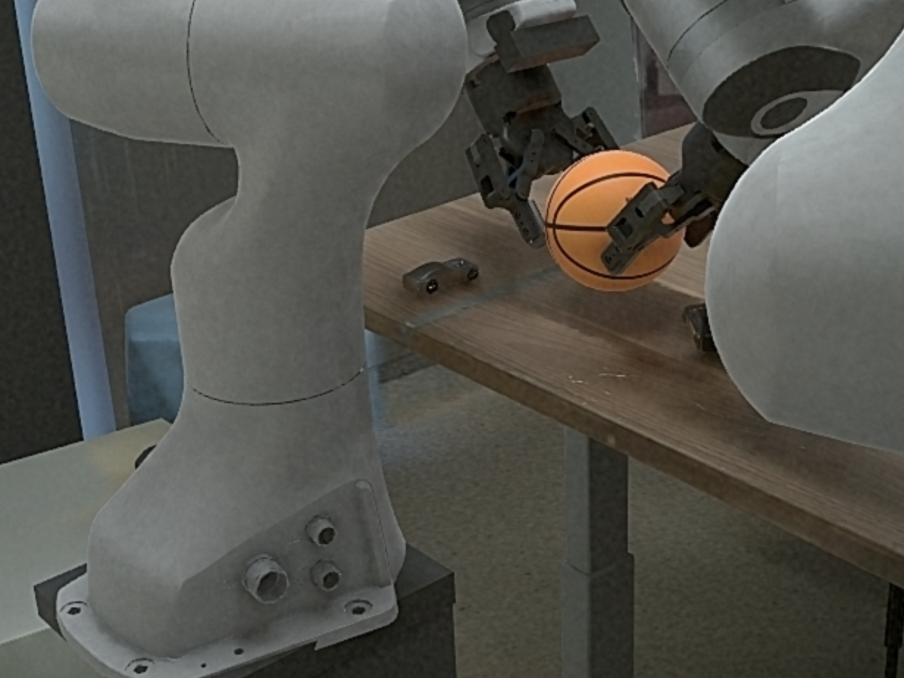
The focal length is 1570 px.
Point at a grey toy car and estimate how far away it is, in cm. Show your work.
Position in the image: (454, 269)
Endpoints: (402, 286), (476, 263)
Span in the image = √((476 − 402)² + (286 − 263)²) = 77 px
Physical span ≈ 7.5 cm
Distance from the camera = focal length × physical span / span in the image = 1570 × 7.5 / 77 = 152.9 cm
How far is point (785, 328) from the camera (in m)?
0.474
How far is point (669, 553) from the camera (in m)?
2.575
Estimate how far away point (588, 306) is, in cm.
136.5
